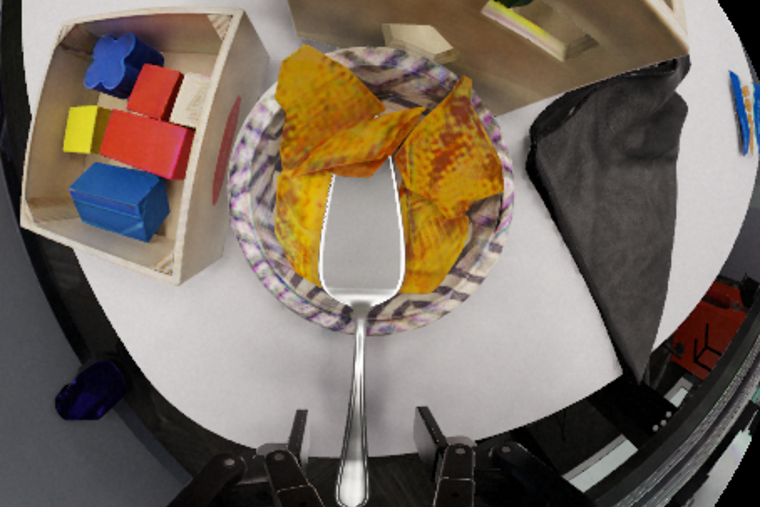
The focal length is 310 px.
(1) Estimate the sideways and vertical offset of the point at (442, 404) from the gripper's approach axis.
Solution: right by 6.9 cm and down by 3.3 cm
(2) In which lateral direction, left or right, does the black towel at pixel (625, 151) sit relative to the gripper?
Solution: right
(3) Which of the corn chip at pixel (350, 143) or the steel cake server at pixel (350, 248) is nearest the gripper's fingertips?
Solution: the steel cake server
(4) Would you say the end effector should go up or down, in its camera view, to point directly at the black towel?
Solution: up
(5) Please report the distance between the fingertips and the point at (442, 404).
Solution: approximately 10.2 cm
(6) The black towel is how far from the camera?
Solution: approximately 16.6 cm
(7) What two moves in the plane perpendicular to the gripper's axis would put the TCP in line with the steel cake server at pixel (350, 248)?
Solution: left by 0.6 cm and up by 8.9 cm
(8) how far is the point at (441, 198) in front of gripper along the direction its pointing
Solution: approximately 1.2 cm
